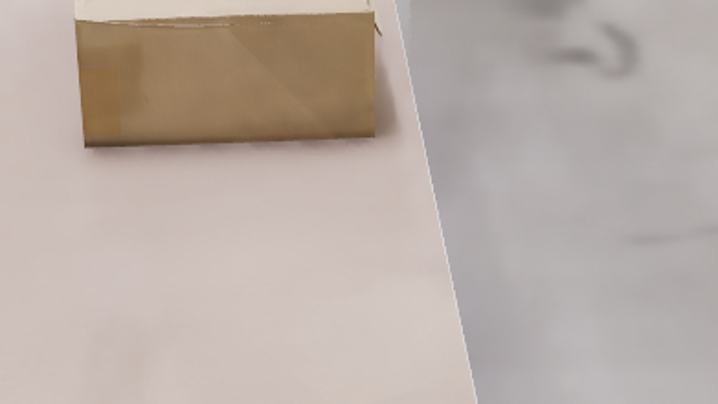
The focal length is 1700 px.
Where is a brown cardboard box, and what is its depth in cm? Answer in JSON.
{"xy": [223, 21], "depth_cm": 103.4}
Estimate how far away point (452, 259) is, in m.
2.57
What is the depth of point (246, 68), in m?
1.05
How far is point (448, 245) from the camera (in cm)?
261.1
